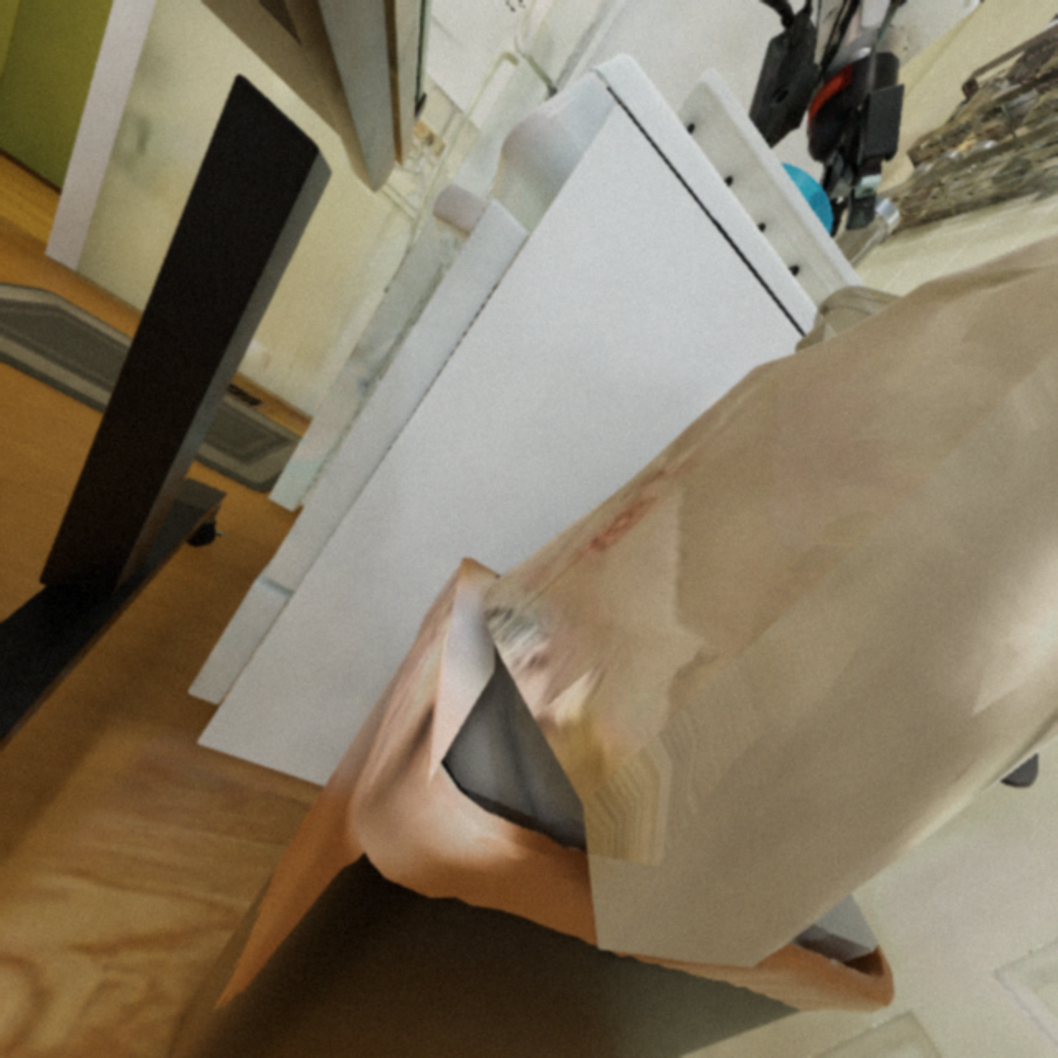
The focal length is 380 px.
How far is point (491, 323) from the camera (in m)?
0.360
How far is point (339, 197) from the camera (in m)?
1.388
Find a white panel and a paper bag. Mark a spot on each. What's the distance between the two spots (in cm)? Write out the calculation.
White panel: at (409, 273), depth ≈ 85.4 cm
Paper bag: at (885, 678), depth ≈ 13.1 cm
Offset across the image ≈ 74.7 cm
Depth offset = 85.4 − 13.1 = 72.3 cm
Straight-line distance = √(offset across the image² + depth offset²) = √(74.7² + 72.3²) = 104.0 cm
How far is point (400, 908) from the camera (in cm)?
16.6
